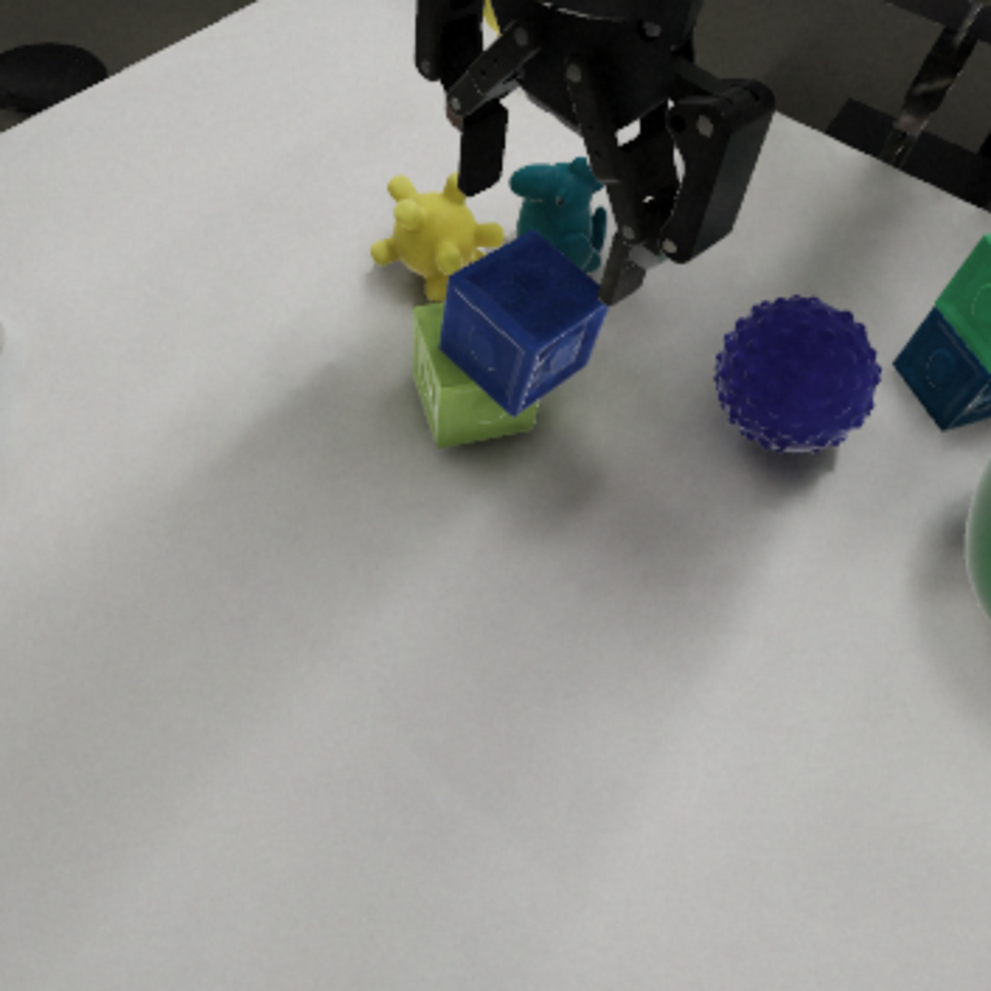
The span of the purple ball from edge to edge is 8.0 centimetres.
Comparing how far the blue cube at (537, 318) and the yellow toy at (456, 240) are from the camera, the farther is the yellow toy.
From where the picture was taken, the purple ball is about 42.8 centimetres away.
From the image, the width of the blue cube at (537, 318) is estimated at 7.3 centimetres.
